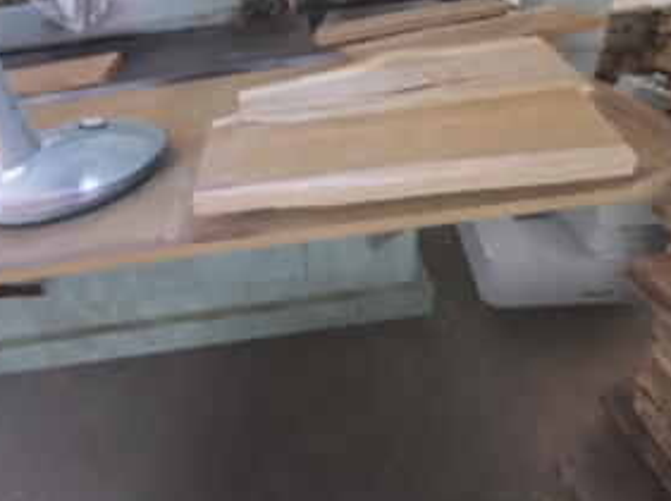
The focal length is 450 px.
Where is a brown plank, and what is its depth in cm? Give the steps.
Pixel: (345, 32)
Endpoints: (313, 37), (508, 1)
Span in pixels = √((508 − 313)² + (37 − 1)²) = 198 px
Actual span ≈ 47.9 cm
Depth = focal length × actual span ÷ span in pixels = 450 × 47.9 ÷ 198 = 108.9 cm
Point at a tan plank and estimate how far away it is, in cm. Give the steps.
Pixel: (361, 161)
Endpoints: (201, 168), (608, 123)
Span in pixels = √((608 − 201)² + (168 − 123)²) = 409 px
Actual span ≈ 47.1 cm
Depth = focal length × actual span ÷ span in pixels = 450 × 47.1 ÷ 409 = 51.8 cm
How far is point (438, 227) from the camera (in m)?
1.849
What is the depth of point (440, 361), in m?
1.335
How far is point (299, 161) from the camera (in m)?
0.534
